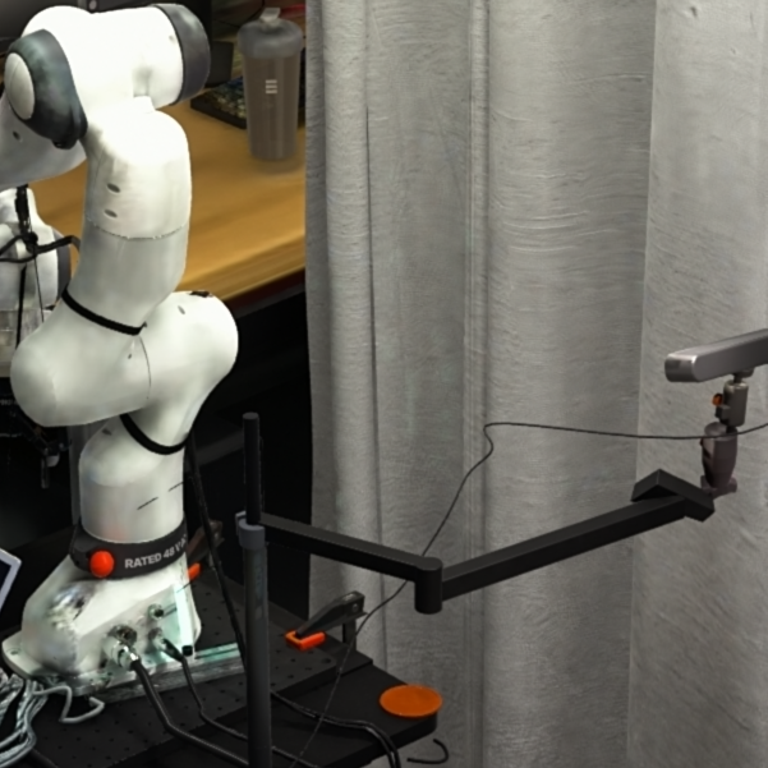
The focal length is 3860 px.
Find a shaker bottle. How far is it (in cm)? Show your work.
Pixel: (267, 79)
Endpoints: (270, 7), (270, 159)
Apparent size = 159 - 7 = 152 px
Real size ≈ 22.7 cm
Distance from the camera = focal length * real size / apparent size = 3860 * 22.7 / 152 = 576.5 cm
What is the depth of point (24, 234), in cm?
423.4
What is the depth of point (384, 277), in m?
4.622
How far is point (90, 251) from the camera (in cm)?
397.4
